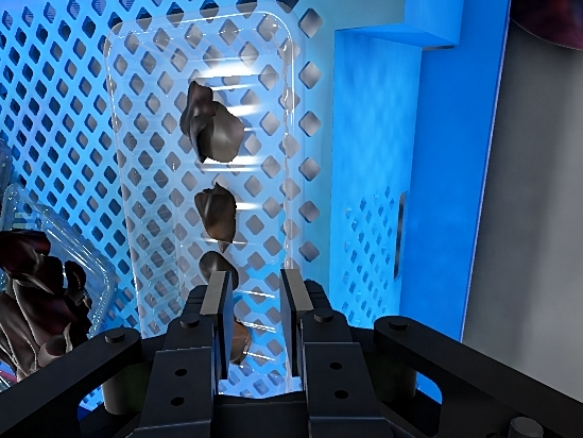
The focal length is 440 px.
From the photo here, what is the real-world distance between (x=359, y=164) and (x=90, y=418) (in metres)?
0.207

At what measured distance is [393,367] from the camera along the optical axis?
0.108 metres

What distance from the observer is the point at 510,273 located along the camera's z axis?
0.376 m

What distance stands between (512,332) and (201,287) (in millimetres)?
333

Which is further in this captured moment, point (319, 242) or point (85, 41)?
point (85, 41)

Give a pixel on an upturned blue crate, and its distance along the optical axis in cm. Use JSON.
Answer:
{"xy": [380, 3], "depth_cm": 21.2}

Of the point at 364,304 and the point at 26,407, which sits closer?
the point at 26,407

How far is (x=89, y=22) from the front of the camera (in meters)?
0.497

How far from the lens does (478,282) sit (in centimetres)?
38.8

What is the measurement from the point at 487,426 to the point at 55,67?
1.117 feet

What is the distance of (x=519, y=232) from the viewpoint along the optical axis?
36.6 centimetres

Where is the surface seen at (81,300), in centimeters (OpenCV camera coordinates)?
(-17.1, 6.7, 33.4)

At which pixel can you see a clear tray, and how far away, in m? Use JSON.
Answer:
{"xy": [210, 48], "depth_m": 0.247}

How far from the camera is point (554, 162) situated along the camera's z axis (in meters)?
0.346

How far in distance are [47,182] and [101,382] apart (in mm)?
305

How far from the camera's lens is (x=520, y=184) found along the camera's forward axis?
0.358 metres

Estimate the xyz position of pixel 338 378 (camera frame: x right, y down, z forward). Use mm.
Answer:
(9, 31, 81)

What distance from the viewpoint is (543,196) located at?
0.354 metres

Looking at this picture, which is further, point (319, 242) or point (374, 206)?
point (374, 206)
